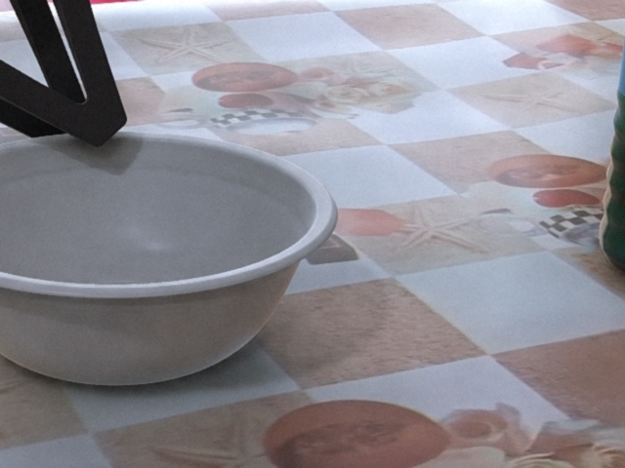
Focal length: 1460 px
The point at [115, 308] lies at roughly 402mm from the camera.
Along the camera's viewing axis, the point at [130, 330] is 409mm out.
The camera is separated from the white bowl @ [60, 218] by 505mm.
